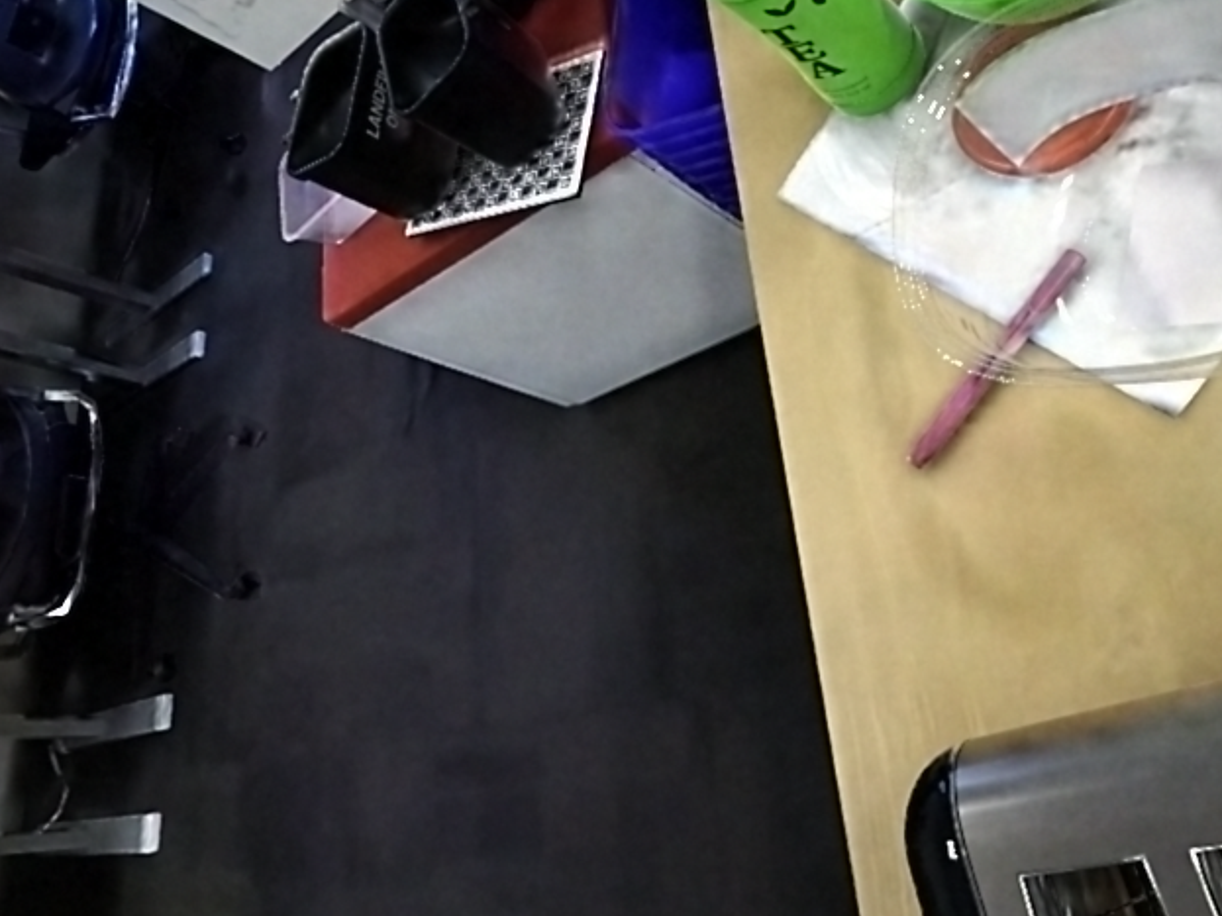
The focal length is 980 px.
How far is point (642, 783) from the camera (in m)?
1.48
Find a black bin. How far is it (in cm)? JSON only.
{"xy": [430, 42], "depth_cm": 115.9}
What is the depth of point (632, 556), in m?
1.60
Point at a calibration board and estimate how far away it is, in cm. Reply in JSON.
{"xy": [463, 206], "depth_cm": 118.9}
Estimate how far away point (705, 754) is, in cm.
142.0
